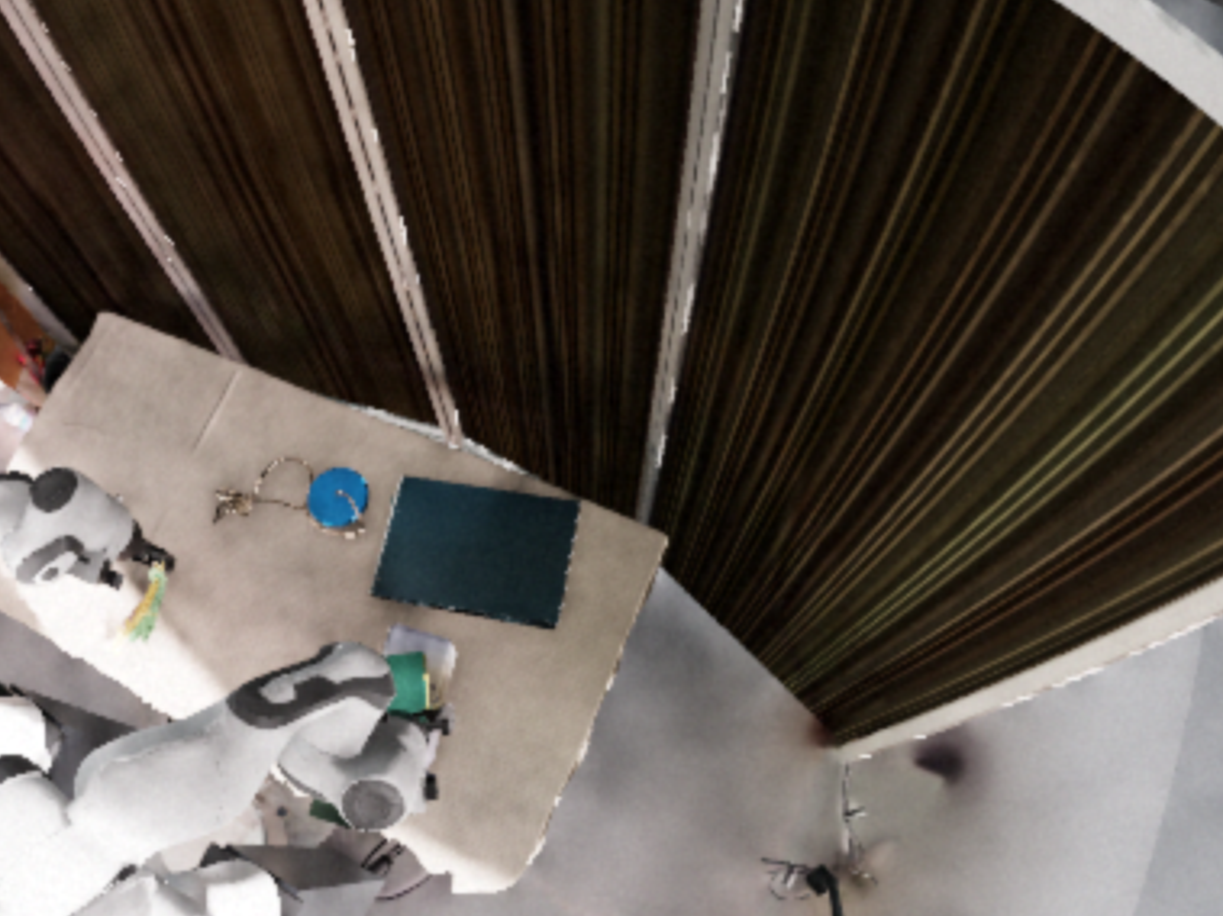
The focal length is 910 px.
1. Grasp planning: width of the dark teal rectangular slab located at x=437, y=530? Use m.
0.21 metres
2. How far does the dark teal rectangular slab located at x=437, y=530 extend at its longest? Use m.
0.30 metres
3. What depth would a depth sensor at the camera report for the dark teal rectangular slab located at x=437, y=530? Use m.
1.46 metres
